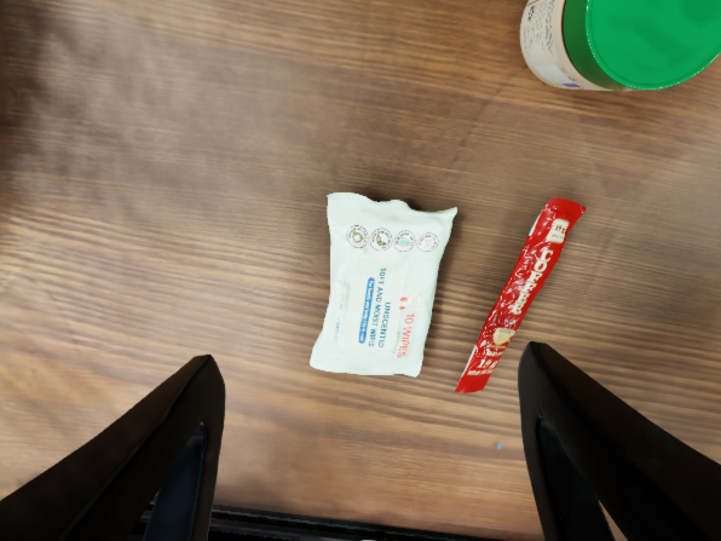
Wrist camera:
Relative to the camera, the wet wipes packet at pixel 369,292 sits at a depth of 29.8 centimetres.
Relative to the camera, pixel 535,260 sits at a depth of 30.7 centimetres.
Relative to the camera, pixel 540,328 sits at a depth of 34.5 centimetres.
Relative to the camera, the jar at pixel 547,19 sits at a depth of 22.8 centimetres.
